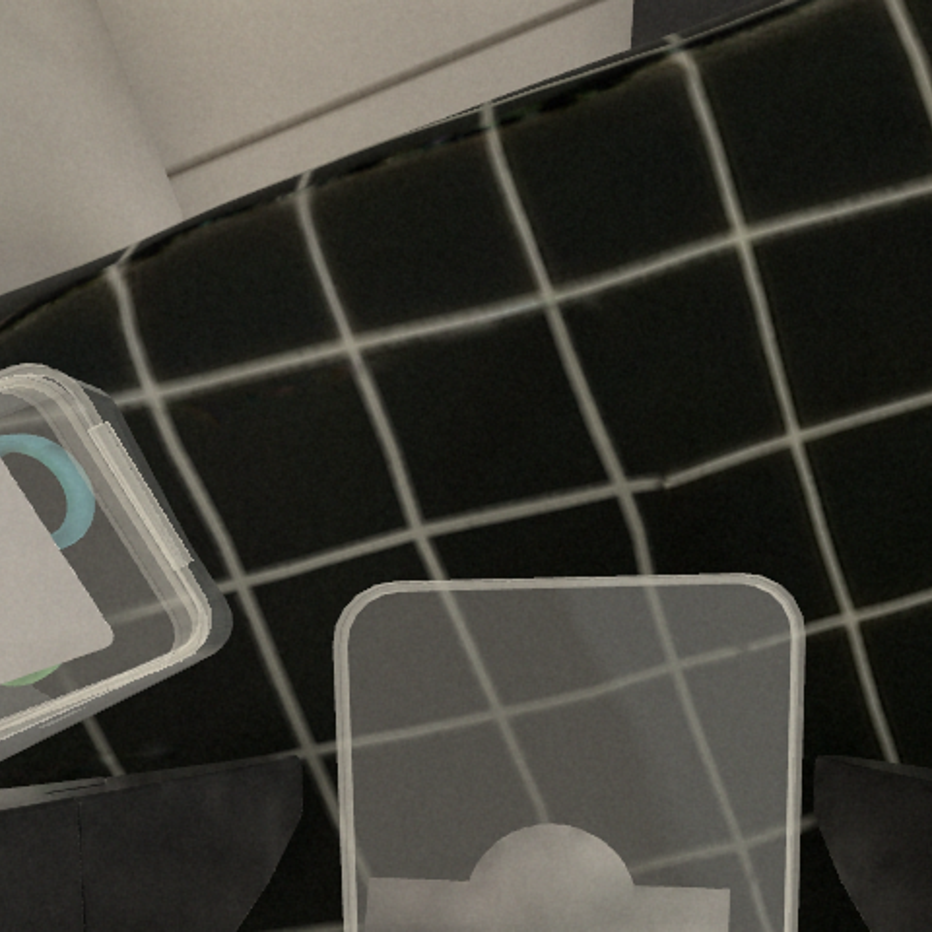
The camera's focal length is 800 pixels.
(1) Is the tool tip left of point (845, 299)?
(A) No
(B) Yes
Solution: B
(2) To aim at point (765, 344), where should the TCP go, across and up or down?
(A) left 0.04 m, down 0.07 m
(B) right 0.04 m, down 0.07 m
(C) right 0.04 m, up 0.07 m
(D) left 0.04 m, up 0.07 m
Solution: C
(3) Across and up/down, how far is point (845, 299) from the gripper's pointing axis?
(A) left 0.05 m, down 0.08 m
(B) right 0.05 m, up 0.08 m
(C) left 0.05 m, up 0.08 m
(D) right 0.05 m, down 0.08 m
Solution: B
